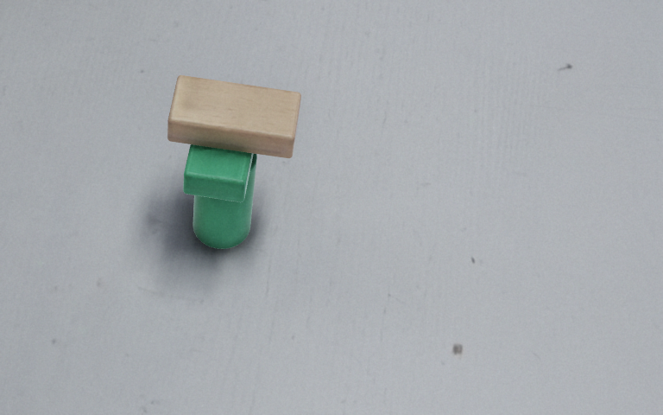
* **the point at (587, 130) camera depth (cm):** 89.4
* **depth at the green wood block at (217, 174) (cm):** 75.0
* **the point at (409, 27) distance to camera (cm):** 92.9
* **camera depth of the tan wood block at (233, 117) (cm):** 75.1
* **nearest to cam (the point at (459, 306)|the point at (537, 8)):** point at (459, 306)
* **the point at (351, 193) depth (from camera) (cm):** 85.1
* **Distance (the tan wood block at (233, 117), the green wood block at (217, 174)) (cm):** 2.8
